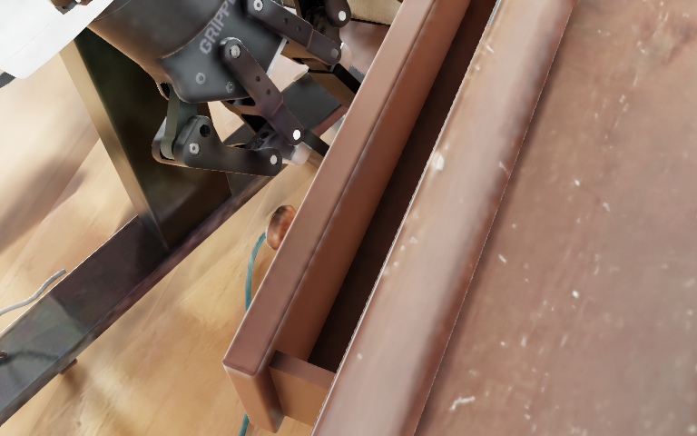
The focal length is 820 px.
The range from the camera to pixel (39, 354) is 89.2 cm.
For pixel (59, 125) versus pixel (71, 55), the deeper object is pixel (59, 125).
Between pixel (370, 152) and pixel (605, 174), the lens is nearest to pixel (605, 174).
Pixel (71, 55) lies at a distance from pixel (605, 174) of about 47.6 cm.
